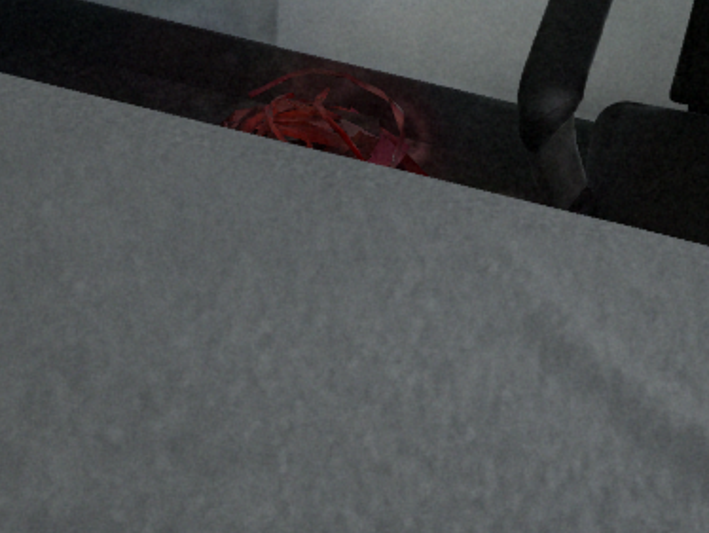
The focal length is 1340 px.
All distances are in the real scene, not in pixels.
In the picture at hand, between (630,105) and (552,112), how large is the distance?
0.32m

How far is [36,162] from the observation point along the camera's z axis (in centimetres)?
49.9

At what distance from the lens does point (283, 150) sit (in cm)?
51.7

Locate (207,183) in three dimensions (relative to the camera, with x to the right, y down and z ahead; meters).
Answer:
(-0.054, -0.030, 0.495)

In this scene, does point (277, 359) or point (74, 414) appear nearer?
point (74, 414)

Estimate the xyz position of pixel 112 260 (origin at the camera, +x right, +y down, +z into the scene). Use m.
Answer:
(-0.081, -0.002, 0.454)

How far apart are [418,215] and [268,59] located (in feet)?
4.87

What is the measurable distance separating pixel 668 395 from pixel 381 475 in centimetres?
9.8

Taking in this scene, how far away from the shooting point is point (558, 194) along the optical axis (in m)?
0.97

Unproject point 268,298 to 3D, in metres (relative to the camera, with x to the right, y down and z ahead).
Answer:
(-0.028, 0.011, 0.442)

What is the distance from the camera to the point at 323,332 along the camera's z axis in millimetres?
429

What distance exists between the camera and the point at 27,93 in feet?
1.76

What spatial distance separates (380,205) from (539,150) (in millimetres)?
388

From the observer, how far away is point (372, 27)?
185.7 centimetres

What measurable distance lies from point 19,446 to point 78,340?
1.95 inches

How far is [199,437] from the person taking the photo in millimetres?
388

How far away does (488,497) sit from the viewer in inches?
14.78

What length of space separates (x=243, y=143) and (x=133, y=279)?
0.10m

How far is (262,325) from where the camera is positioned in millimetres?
429
